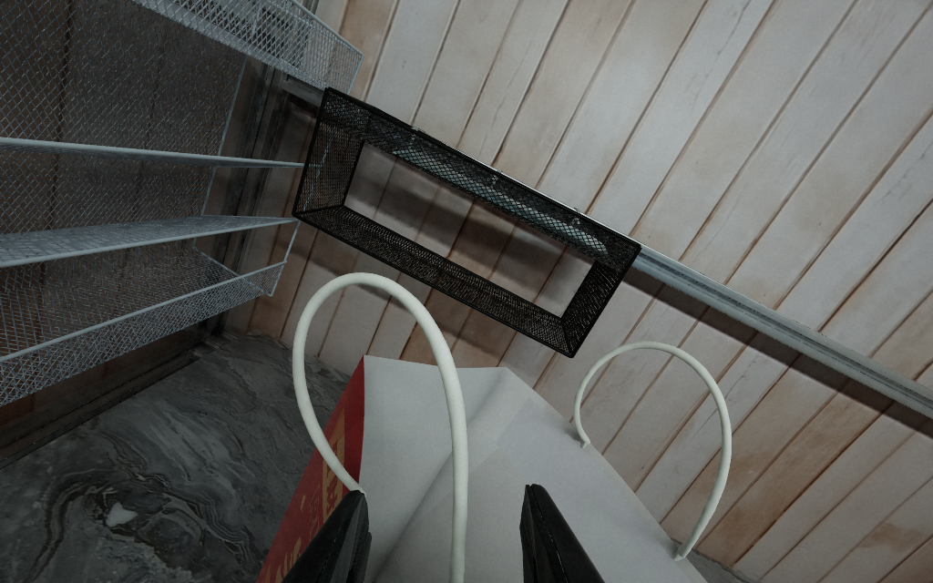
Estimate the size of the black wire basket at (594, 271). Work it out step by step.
Physical size ≈ 34.4 cm
Edge pixels: (308, 148), (608, 302)
Size in the image = √((608 − 308)² + (302 − 148)²) = 337 px
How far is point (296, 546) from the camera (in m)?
0.201
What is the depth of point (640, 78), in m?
0.454
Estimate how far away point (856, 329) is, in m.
0.496
